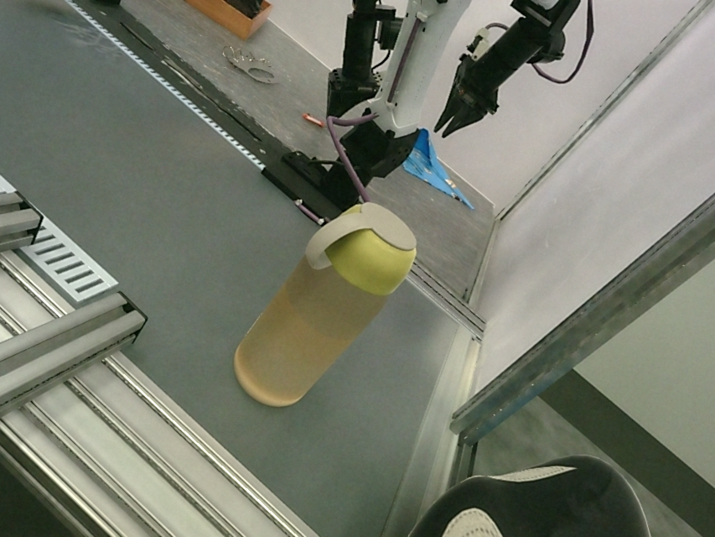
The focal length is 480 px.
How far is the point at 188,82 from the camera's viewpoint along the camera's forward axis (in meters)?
0.760

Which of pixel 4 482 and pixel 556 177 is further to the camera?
pixel 556 177

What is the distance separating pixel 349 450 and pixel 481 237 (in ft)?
2.583

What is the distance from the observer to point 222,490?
1.044ft

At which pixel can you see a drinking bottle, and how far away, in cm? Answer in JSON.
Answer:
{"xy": [324, 318], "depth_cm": 33.3}

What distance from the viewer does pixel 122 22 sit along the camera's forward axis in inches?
30.70

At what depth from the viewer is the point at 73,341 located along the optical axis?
0.955 feet

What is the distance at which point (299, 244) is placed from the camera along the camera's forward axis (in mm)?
605

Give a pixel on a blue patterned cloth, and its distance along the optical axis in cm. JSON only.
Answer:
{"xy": [416, 165], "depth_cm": 118.6}

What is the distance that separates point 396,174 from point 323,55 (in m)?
0.642

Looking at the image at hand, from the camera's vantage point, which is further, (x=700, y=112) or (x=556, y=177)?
(x=556, y=177)

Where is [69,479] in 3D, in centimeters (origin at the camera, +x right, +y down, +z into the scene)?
(-16.6, 12.1, 26.8)

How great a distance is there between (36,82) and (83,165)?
0.475 feet

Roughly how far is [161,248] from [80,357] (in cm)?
17.5

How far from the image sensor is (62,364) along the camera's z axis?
278 mm

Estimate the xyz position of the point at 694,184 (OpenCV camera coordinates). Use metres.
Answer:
(0.347, -0.087, 0.507)

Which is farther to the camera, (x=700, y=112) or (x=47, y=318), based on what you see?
(x=700, y=112)

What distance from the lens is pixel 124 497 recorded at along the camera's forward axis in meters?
0.281

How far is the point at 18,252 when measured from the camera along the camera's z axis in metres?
0.353
